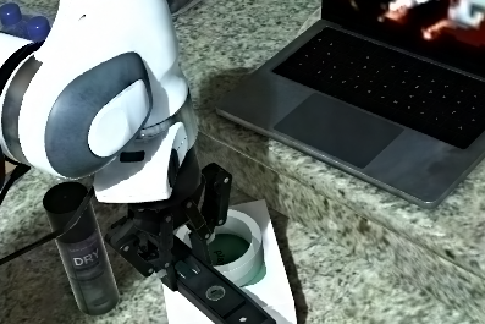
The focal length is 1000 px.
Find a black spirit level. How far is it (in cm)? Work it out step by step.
Location: (227, 307)
Opposite edges: (199, 310), (227, 278)
Apparent size = sqrt((227 - 199)^2 + (310 - 278)^2) = 43 px
Actual size: about 4.2 cm
Distance = focal length * actual size / apparent size = 1000 * 4.2 / 43 = 97.7 cm
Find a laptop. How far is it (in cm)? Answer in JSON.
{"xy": [441, 5], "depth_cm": 118.7}
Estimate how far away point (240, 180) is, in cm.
128.8
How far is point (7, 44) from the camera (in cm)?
78.5
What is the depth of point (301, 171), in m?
1.152
